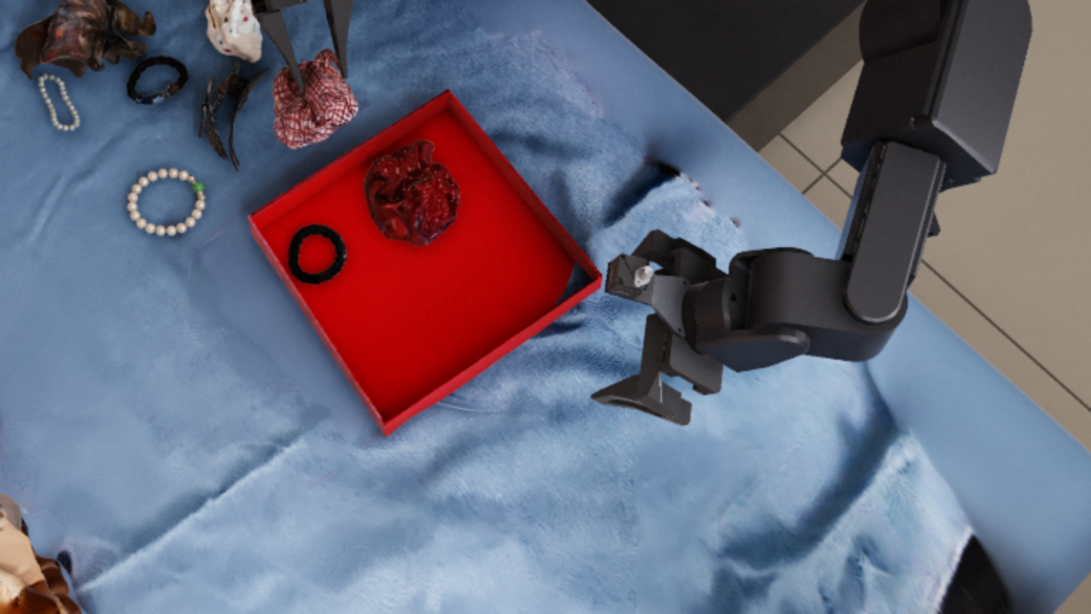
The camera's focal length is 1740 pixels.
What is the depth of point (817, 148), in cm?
222.1
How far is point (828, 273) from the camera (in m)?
1.285
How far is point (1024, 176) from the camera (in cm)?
222.2
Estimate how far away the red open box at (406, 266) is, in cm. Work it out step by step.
True size ≈ 24.5 cm
Opposite edges: (314, 328), (528, 185)
Size in the image = √((528 − 314)² + (328 − 185)²) = 257 px
Distance = focal length × true size / size in the image = 1740 × 24.5 / 257 = 165.9 cm
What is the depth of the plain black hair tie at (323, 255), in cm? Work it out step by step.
True size ≈ 5.4 cm
Opposite edges: (288, 249), (346, 259)
Size in the image = √((346 − 288)² + (259 − 249)²) = 59 px
Distance = focal length × true size / size in the image = 1740 × 5.4 / 59 = 159.3 cm
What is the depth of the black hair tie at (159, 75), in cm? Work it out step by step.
True size ≈ 5.9 cm
Opposite edges: (134, 102), (176, 59)
Size in the image = √((176 − 134)² + (102 − 59)²) = 60 px
Distance = focal length × true size / size in the image = 1740 × 5.9 / 60 = 171.1 cm
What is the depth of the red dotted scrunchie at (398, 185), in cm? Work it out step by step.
True size ≈ 9.0 cm
Opposite edges: (386, 155), (436, 237)
Size in the image = √((436 − 386)² + (237 − 155)²) = 96 px
Distance = focal length × true size / size in the image = 1740 × 9.0 / 96 = 163.1 cm
